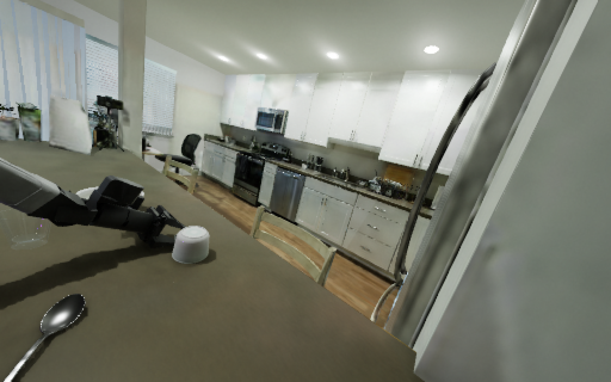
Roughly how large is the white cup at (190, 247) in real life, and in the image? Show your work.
Physical span ≈ 10.4 cm
Opposite edges: (190, 225), (190, 263)
Span in pixels = 263 − 225 = 38 px
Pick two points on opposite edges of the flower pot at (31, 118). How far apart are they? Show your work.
Physical span ≈ 24.4 cm
Opposite edges: (28, 102), (28, 142)
Span in pixels = 142 − 102 = 40 px
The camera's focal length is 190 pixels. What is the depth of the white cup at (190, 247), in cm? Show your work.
Depth = focal length × physical span ÷ span in pixels = 190 × 10.4 ÷ 38 = 52.0 cm
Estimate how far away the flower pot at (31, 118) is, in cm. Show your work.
Depth = focal length × physical span ÷ span in pixels = 190 × 24.4 ÷ 40 = 115.9 cm
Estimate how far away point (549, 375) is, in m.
0.27
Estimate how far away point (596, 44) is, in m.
0.23
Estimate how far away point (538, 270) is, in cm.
26.8
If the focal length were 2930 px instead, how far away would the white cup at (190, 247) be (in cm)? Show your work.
Depth = focal length × physical span ÷ span in pixels = 2930 × 10.4 ÷ 38 = 801.9 cm
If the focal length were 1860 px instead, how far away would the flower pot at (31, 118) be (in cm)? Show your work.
Depth = focal length × physical span ÷ span in pixels = 1860 × 24.4 ÷ 40 = 1134.6 cm
